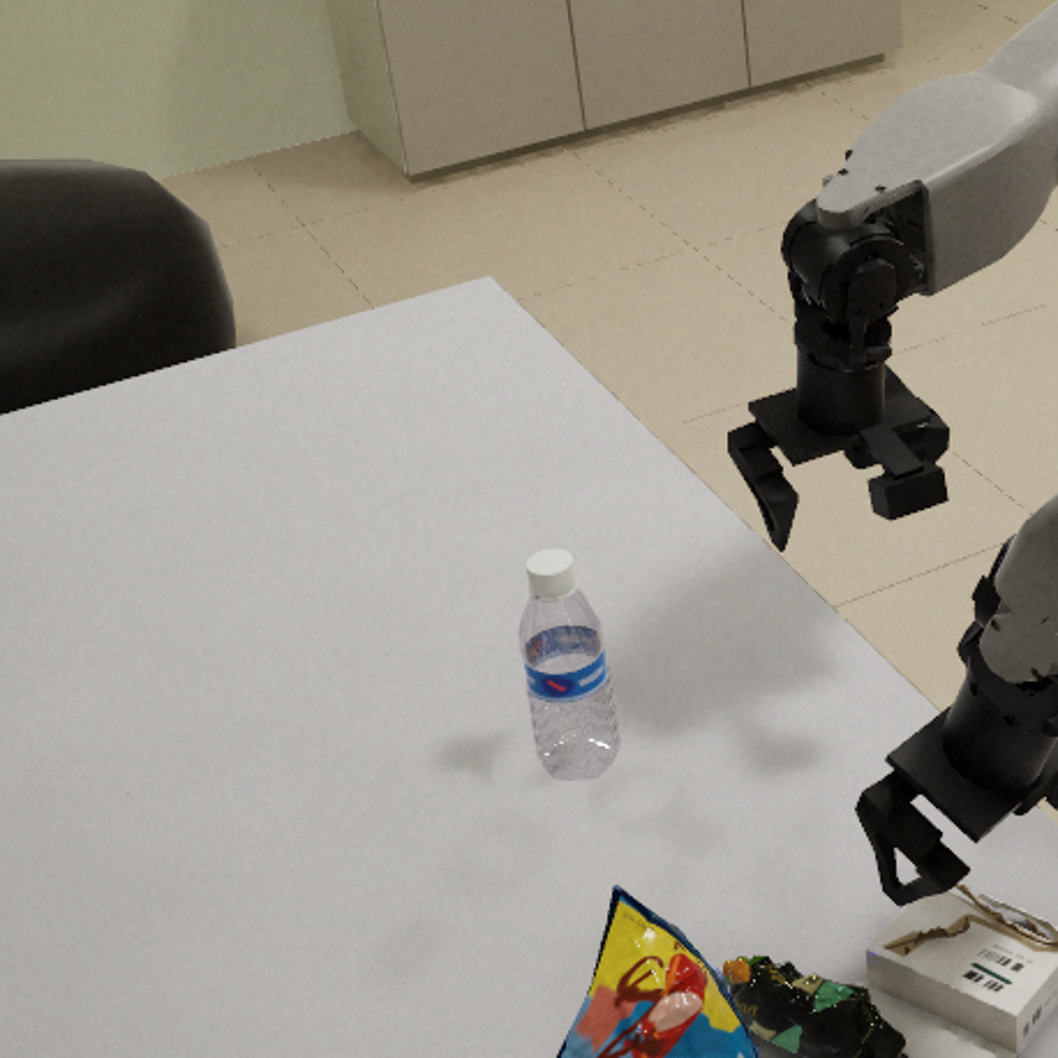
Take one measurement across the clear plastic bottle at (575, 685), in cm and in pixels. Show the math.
True span: about 5.7 cm
Edge pixels: (526, 693), (611, 680)
Span in pixels = sqrt((611 - 526)^2 + (693 - 680)^2) = 86 px
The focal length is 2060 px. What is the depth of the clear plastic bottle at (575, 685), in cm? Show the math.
Distance = focal length * true span / span in pixels = 2060 * 5.7 / 86 = 136.5 cm
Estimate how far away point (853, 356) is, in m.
1.264
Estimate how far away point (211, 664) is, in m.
1.557
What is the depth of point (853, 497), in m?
3.135
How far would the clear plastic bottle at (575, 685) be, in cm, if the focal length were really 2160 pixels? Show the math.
Distance = focal length * true span / span in pixels = 2160 * 5.7 / 86 = 143.2 cm
